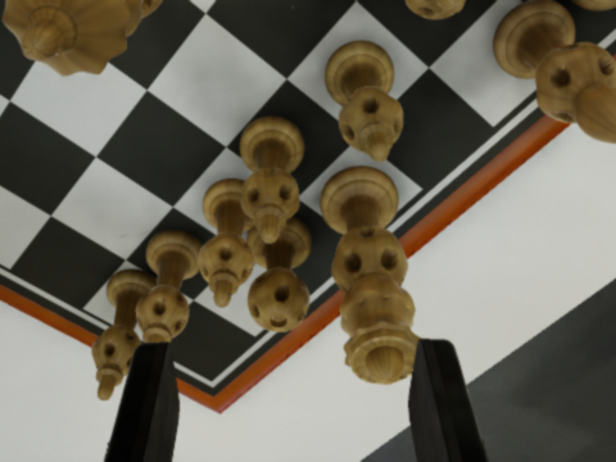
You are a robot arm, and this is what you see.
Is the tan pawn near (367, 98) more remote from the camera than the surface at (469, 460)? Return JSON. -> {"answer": true}
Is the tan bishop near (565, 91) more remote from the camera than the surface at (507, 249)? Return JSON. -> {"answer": false}
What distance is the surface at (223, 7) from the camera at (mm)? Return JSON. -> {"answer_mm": 234}
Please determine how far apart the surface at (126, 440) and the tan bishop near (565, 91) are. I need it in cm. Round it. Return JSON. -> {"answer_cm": 17}
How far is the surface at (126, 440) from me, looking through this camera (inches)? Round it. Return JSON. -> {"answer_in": 4}
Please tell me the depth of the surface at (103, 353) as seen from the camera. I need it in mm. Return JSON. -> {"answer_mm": 266}
